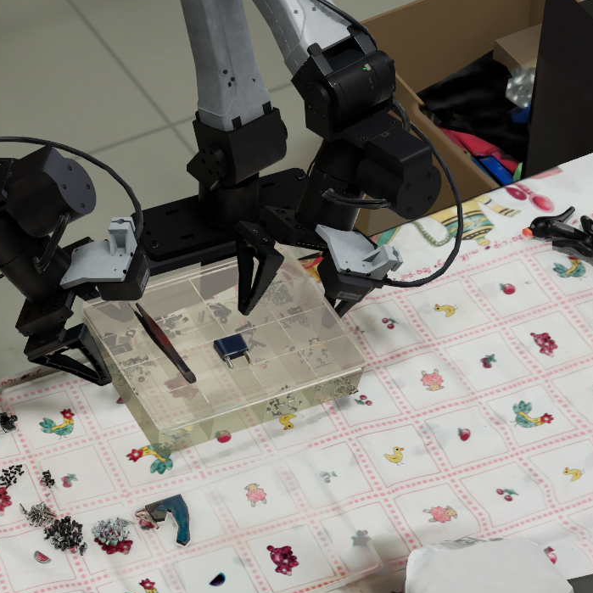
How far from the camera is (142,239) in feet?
9.237

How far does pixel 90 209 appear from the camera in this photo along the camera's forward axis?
8.274 ft

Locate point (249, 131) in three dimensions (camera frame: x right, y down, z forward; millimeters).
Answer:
(-47, -166, 2729)

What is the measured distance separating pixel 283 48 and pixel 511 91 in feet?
3.906

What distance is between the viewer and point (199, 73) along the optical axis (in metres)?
2.726

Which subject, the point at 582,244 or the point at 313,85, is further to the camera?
the point at 582,244

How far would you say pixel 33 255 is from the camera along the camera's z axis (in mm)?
2557

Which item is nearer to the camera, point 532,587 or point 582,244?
point 532,587

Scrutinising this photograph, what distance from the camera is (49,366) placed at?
259.9 cm

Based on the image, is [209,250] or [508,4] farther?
[508,4]

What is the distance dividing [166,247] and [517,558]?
0.544 metres

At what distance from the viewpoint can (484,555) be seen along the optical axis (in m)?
2.490

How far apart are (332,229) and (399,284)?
83mm

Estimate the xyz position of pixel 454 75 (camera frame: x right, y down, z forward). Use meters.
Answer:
(0.220, -0.309, 3.799)

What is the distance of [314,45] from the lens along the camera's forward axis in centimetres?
253.1

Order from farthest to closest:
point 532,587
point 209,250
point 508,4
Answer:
point 508,4
point 209,250
point 532,587

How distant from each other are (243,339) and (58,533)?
25.7 cm

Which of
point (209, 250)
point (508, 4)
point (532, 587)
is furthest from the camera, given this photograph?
point (508, 4)

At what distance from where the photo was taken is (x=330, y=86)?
99.34 inches

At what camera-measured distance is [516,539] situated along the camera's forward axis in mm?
2518

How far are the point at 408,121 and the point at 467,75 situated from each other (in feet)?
3.972

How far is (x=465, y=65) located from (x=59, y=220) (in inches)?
58.54

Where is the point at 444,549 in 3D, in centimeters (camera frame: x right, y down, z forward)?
(13.6, 23.1, 248.8)
